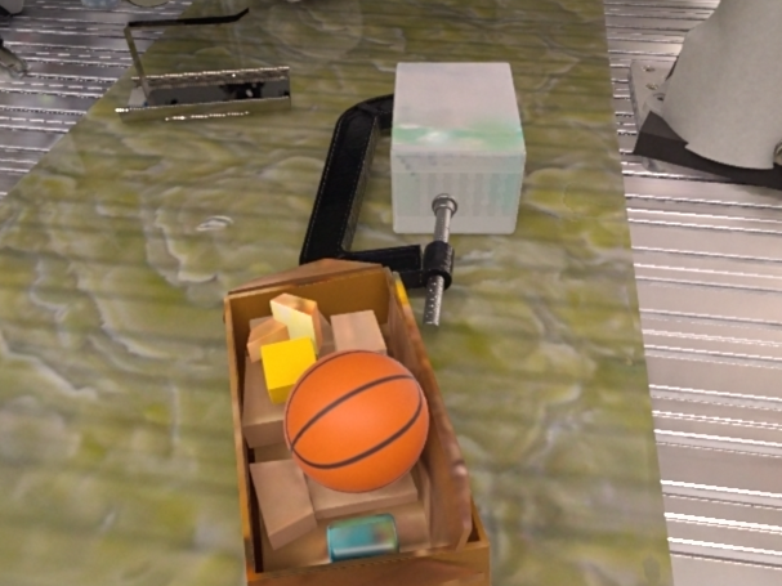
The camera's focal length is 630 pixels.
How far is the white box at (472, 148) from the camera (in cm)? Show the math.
True size ≈ 10.8 cm
Endpoints: (391, 148), (524, 148)
Size in the image = 524 - 391 = 133 px
Depth = focal length · true size / size in the image = 630 · 10.8 / 133 = 51.2 cm
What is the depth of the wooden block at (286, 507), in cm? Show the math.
True size ≈ 3.6 cm
Endpoints: (274, 461), (295, 539)
Size in the image = √((295 - 274)² + (539 - 461)²) = 81 px
Depth = focal length · true size / size in the image = 630 · 3.6 / 81 = 28.0 cm
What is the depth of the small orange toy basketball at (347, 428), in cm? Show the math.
True size ≈ 5.9 cm
Endpoints: (304, 472), (407, 369)
Size in the image = √((407 - 304)² + (472 - 369)²) = 146 px
Depth = focal length · true size / size in the image = 630 · 5.9 / 146 = 25.5 cm
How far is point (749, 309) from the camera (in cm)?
51.6
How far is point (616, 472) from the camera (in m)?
0.418
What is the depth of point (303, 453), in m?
0.252
